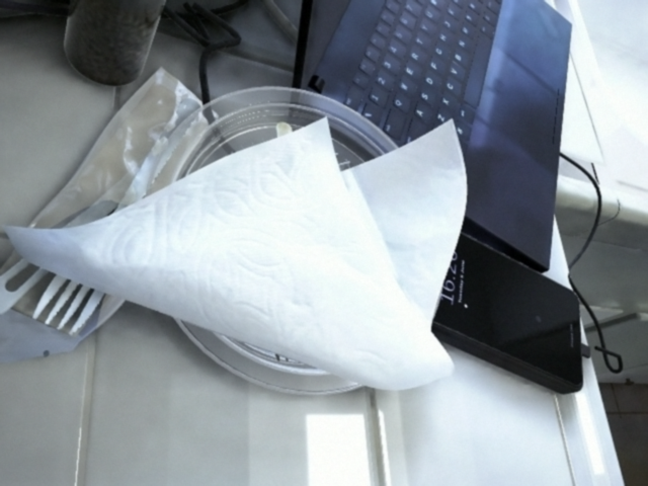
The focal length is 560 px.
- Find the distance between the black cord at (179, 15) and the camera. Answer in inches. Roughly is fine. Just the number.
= 14
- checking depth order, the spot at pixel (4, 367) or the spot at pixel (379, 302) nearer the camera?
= spot at pixel (4, 367)
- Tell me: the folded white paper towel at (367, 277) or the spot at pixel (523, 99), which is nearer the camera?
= folded white paper towel at (367, 277)
